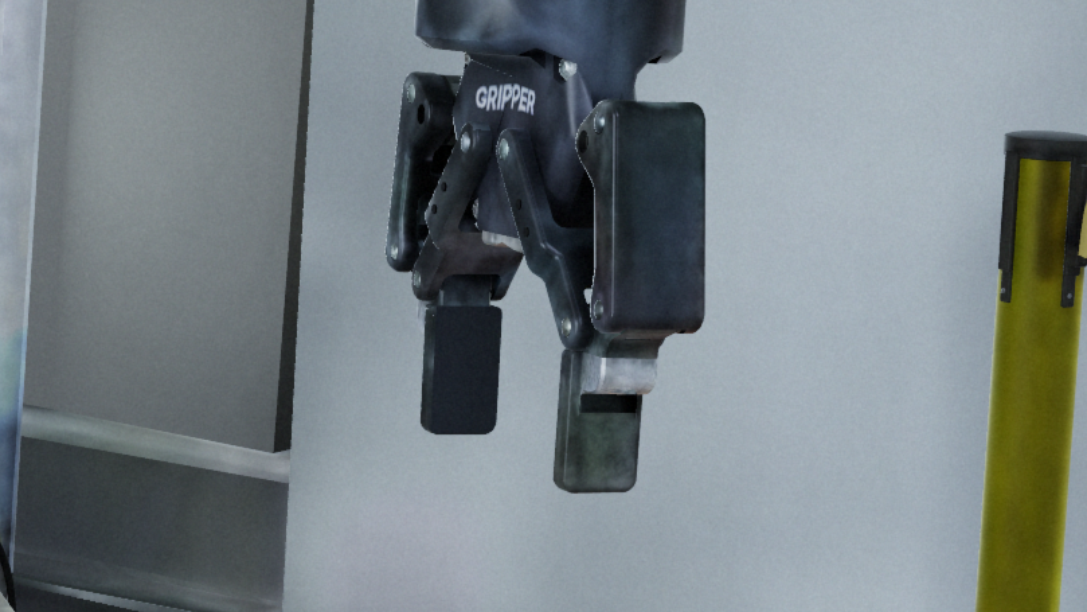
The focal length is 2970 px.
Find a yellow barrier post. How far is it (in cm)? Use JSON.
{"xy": [1050, 168], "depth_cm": 219.7}
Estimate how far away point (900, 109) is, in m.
2.599
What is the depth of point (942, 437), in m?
2.605
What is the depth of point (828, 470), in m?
2.663
